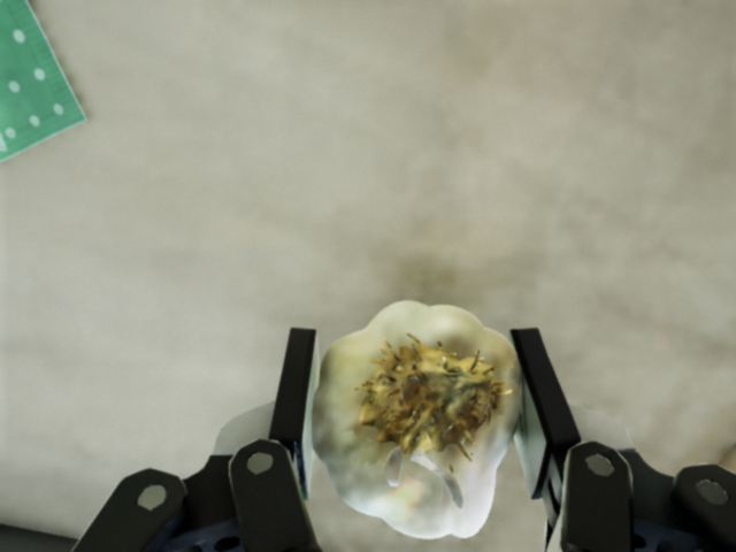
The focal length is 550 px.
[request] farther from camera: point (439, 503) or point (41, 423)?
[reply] point (41, 423)
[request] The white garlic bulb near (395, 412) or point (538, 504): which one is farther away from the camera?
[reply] point (538, 504)
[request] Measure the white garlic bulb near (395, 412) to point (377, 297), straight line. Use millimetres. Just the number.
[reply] 64
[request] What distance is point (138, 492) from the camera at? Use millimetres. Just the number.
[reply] 100
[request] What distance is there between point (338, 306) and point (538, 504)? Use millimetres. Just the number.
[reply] 120
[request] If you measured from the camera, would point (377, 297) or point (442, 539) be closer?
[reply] point (377, 297)
